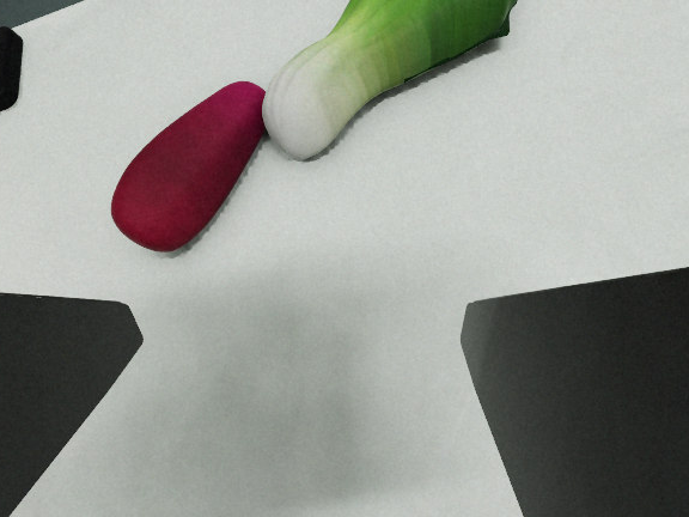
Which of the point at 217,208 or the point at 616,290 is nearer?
the point at 616,290

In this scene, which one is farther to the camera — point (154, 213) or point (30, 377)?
point (154, 213)

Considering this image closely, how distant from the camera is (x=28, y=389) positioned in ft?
0.192

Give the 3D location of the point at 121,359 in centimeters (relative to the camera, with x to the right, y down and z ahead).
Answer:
(-4.7, 2.1, 7.9)

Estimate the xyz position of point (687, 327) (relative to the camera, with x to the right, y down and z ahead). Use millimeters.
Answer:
(26, 5, 25)

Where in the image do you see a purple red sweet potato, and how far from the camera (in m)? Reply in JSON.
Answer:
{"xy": [196, 154], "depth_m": 0.185}

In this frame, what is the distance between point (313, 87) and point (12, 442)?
0.173 m

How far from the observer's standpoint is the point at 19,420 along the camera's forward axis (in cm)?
5.7

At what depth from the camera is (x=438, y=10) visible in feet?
0.583

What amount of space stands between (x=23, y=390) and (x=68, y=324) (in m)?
0.012

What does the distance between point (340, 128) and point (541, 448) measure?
18.1cm

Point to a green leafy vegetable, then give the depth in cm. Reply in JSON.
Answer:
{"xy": [358, 66], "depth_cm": 18.5}

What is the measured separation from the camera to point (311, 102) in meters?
0.181

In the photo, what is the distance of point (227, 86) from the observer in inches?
7.81

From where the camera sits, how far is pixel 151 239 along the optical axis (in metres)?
0.180

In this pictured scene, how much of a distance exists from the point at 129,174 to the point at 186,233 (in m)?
0.037

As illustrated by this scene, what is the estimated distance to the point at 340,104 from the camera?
0.613 ft

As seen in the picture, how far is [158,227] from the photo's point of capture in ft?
0.587

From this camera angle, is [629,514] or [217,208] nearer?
[629,514]
